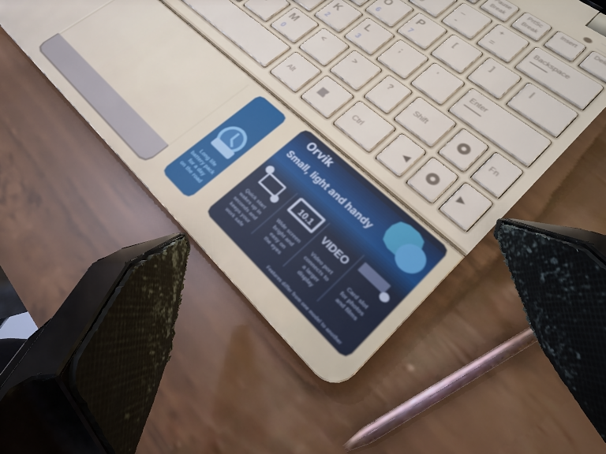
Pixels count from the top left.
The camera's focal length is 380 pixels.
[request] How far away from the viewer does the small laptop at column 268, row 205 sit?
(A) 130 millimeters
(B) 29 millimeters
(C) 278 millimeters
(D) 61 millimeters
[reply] A
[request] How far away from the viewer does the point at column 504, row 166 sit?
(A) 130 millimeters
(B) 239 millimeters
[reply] A
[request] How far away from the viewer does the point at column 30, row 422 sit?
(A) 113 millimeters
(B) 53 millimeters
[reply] B
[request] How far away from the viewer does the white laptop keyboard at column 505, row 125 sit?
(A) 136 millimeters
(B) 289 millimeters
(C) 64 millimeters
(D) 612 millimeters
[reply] A
